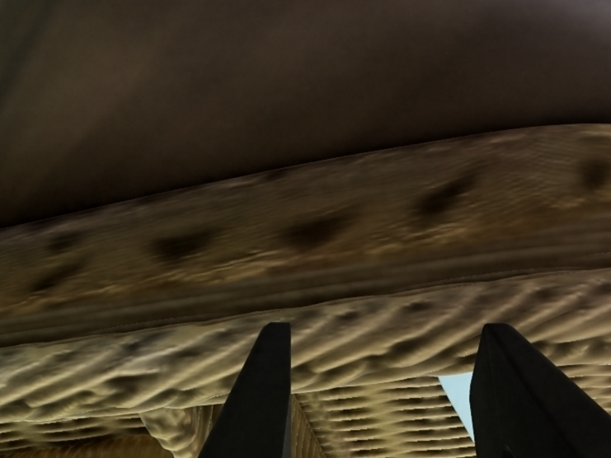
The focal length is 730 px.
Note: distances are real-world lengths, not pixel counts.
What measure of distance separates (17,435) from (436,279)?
0.197 meters

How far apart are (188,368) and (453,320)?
0.048m

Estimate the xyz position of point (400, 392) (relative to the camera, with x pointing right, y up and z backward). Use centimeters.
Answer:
(3.0, -5.1, -22.8)

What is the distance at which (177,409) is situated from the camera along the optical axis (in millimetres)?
147

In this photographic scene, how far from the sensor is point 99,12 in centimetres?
16.0

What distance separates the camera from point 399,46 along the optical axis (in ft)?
0.521

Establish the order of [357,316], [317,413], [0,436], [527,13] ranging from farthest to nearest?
[0,436], [317,413], [527,13], [357,316]

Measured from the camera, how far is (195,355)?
132 mm

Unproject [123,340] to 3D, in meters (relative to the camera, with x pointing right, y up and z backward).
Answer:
(-0.035, -0.021, -0.138)

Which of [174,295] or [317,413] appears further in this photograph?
[317,413]

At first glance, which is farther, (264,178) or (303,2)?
(264,178)

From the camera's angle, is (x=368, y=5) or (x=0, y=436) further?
(x=0, y=436)

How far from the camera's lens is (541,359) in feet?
0.261

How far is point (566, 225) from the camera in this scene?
13.5cm

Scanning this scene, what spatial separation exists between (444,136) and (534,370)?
0.337ft

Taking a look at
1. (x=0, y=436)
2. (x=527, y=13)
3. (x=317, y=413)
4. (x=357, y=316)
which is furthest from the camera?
(x=0, y=436)

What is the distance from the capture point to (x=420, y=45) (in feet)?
0.519

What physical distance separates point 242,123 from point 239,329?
0.204ft

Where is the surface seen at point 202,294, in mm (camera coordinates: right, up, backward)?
(-21, -14, -151)

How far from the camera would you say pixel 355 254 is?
0.476ft

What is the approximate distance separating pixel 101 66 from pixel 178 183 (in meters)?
0.036

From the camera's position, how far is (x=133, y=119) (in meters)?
0.178
